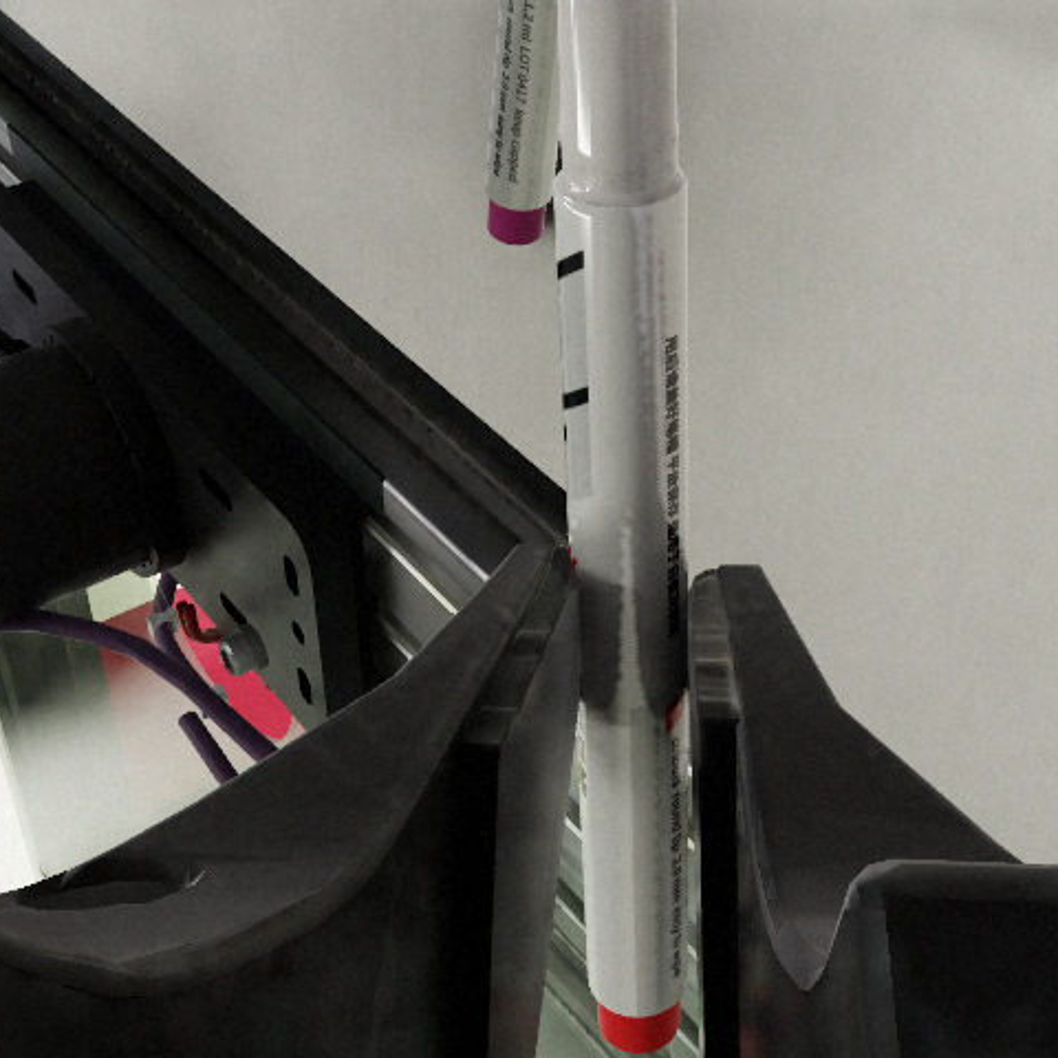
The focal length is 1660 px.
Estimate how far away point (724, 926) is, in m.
0.110
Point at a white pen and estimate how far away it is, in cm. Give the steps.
Position in the image: (622, 483)
Edges: (568, 526), (687, 526)
Apparent size = 687 - 568 = 119 px
Real size ≈ 1.0 cm
Depth = focal length × real size / apparent size = 1660 × 1.0 / 119 = 13.9 cm
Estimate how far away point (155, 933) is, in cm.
6.4
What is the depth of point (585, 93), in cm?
11.8
